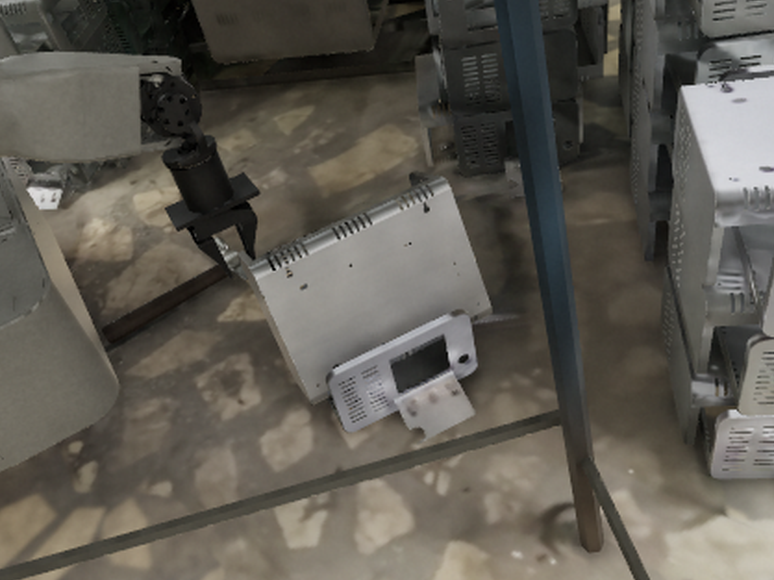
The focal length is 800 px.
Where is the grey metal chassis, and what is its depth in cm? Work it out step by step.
Position in the image: (319, 334)
Endpoints: (272, 330), (468, 239)
Size in the image = √((468 - 272)² + (330 - 239)²) = 216 px
Physical size ≈ 25.9 cm
Depth = focal length × physical size / size in the image = 800 × 25.9 / 216 = 95.9 cm
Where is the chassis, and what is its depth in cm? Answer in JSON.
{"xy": [486, 106], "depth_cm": 119.5}
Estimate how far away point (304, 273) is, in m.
0.913
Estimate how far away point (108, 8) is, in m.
1.497
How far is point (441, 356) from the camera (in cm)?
103.4
